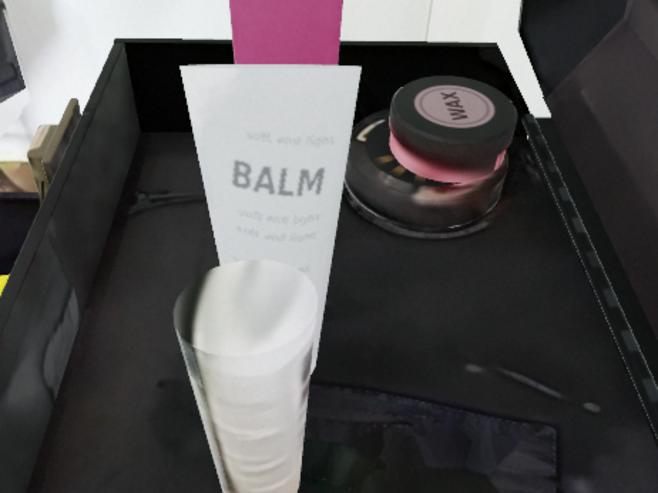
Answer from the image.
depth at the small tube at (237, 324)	5.7 inches.
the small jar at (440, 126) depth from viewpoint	12.5 inches.
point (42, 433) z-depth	9.5 inches.
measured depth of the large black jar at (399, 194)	12.7 inches.
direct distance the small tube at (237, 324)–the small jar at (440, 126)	8.0 inches.
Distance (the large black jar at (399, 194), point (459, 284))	2.0 inches.
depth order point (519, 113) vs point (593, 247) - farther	Point (519, 113).
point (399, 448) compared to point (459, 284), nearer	Point (399, 448).
